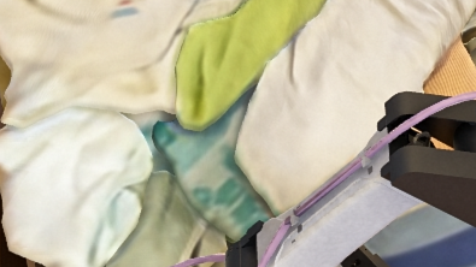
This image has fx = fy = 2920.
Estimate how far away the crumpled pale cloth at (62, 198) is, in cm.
282.5
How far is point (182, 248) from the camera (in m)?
2.80
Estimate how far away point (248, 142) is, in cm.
282.1
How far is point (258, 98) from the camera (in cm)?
282.4
